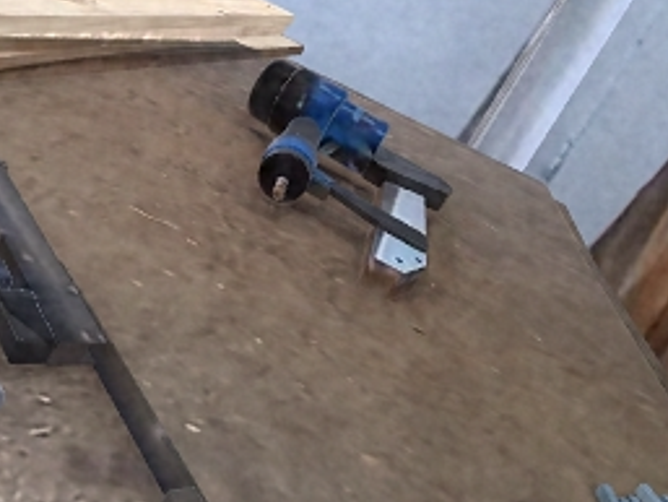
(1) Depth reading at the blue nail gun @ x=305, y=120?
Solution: 0.907 m.
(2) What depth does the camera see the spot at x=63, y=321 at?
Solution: 0.430 m.
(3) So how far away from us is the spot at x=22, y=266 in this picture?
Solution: 0.450 m.
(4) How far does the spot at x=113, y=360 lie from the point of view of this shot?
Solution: 0.433 m.
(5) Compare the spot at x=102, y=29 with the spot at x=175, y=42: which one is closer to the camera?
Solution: The spot at x=102, y=29.
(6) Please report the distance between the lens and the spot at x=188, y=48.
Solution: 1.078 m.
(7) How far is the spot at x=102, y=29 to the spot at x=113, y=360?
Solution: 0.577 m.
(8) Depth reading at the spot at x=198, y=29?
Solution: 1.127 m.
